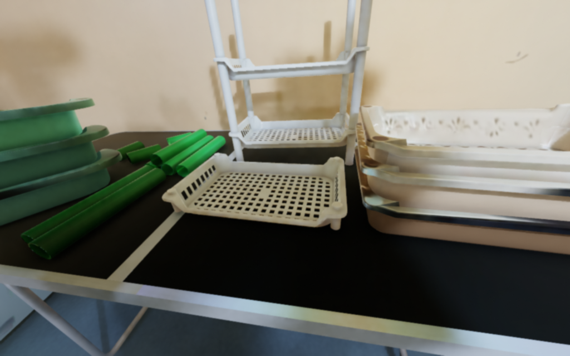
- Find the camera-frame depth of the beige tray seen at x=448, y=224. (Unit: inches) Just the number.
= 9.0
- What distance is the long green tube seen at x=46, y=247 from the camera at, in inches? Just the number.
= 9.9
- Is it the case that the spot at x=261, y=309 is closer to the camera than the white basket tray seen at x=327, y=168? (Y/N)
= Y.
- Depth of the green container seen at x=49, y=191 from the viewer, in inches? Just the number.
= 13.9
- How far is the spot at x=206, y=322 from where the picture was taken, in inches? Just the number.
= 34.0
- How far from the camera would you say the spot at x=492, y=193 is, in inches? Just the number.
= 8.0
